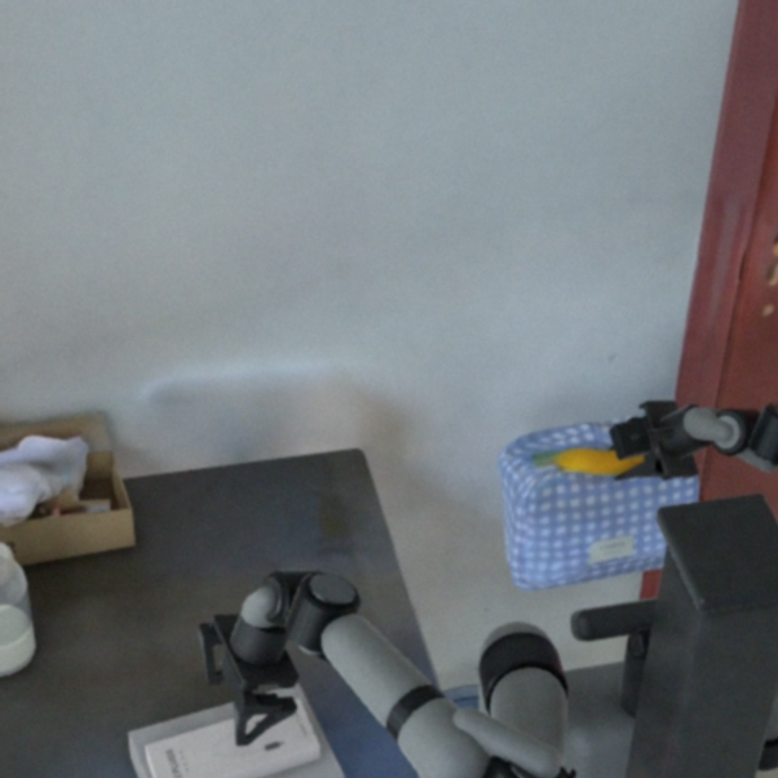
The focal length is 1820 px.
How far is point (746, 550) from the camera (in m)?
1.683
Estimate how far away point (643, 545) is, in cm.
241.7
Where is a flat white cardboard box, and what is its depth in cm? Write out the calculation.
Position in the image: (209, 746)
Opposite edges: (153, 777), (311, 727)
Span in pixels = √((311 − 153)² + (777 − 727)²) = 166 px
Actual span ≈ 17.9 cm
Depth = focal length × actual span / span in pixels = 1820 × 17.9 / 166 = 196.3 cm
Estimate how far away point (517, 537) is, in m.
2.364
